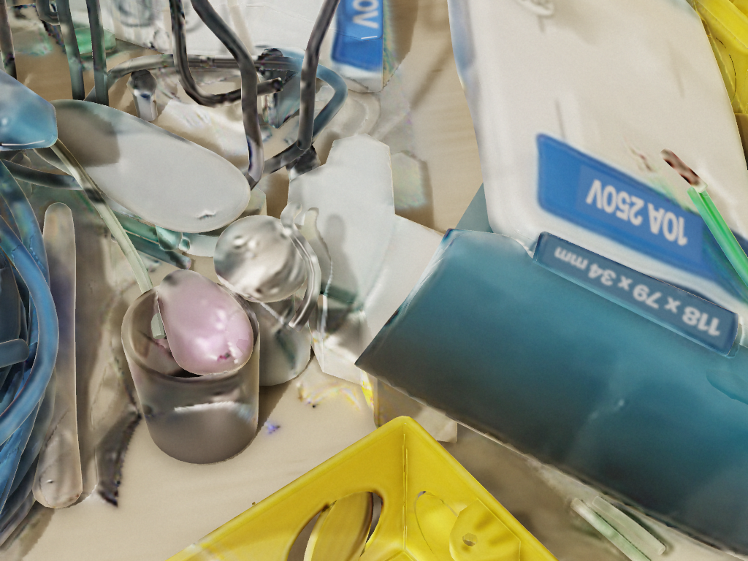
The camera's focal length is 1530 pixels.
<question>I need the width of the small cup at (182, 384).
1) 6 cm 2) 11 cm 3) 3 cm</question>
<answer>3)</answer>
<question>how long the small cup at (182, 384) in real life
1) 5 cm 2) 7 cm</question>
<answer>1)</answer>
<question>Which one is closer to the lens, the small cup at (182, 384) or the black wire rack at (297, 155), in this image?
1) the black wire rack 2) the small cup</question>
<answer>2)</answer>
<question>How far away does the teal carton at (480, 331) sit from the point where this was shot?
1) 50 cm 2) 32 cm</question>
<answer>2)</answer>
